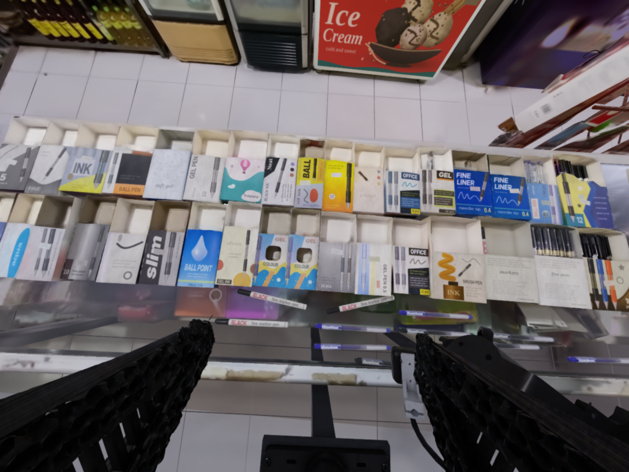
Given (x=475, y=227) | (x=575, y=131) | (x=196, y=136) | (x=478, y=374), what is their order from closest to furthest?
(x=478, y=374), (x=475, y=227), (x=196, y=136), (x=575, y=131)

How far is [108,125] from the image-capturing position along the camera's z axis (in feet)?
1.357

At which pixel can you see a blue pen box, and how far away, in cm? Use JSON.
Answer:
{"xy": [209, 240], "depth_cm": 38.1}

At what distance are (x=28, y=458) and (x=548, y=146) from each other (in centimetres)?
106.6

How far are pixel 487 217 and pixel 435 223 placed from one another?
0.091m

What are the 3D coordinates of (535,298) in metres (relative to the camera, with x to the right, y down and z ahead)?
(0.407, 0.115, 0.370)

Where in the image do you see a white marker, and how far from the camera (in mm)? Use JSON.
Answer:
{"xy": [275, 324], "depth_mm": 367}

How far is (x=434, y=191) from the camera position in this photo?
41.0 centimetres

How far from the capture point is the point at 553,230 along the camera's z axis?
1.328 ft

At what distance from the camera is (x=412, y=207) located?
1.331 feet

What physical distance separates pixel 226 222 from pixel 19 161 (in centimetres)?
43.1

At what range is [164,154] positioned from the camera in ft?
1.332

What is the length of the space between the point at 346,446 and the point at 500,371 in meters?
0.308

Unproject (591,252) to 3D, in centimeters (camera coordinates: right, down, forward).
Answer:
(56.3, 3.4, 40.9)

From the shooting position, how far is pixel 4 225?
0.373m

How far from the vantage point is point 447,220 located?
1.360 feet

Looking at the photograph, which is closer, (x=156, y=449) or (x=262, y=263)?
(x=156, y=449)

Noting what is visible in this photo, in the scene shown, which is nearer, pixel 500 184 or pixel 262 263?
pixel 262 263

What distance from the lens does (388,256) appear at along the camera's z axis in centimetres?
38.3
